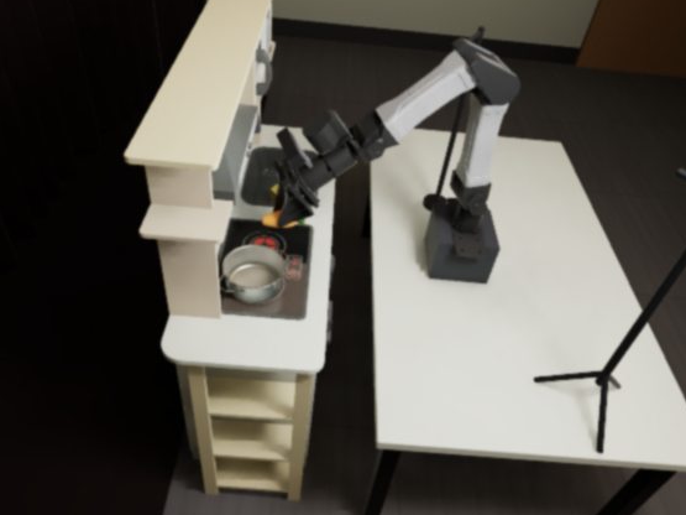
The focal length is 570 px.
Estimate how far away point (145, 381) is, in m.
1.578
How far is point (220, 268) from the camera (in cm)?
115.8
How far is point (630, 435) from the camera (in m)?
1.094
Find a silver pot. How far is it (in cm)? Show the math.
Position in the image: (261, 269)
Edge pixels: (222, 265), (281, 280)
Apparent span = √((281 − 222)² + (280 − 265)²) = 61 px
Physical span ≈ 11.9 cm
Depth = focal length × physical span / apparent span = 570 × 11.9 / 61 = 111.2 cm
